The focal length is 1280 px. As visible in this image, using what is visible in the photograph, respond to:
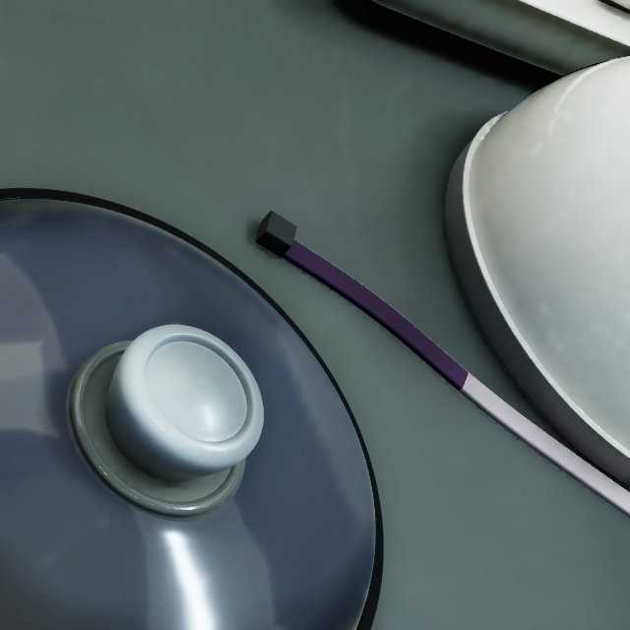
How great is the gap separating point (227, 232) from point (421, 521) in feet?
0.25

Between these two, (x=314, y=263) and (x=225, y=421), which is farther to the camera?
(x=314, y=263)

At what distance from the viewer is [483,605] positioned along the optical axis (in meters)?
0.27

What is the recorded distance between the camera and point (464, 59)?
39.0 centimetres

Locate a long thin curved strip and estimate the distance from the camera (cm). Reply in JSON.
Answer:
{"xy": [273, 223], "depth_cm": 28.8}

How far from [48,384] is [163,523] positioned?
0.03m

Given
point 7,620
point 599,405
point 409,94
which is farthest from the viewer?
point 409,94

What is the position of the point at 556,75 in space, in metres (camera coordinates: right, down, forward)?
(0.079, -0.078, 0.420)

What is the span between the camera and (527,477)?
0.30 m

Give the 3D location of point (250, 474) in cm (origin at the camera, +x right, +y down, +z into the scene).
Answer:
(-1.2, 2.9, 23.3)

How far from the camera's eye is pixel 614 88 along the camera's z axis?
319 mm

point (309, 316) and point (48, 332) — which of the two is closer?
point (48, 332)

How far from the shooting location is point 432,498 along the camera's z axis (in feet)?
0.91

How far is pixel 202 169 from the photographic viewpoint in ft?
0.96

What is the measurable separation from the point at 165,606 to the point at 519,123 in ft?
0.57

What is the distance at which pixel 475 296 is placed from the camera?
31.9 centimetres

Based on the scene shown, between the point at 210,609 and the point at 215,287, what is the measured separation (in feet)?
0.23

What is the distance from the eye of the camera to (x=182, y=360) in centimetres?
21.8
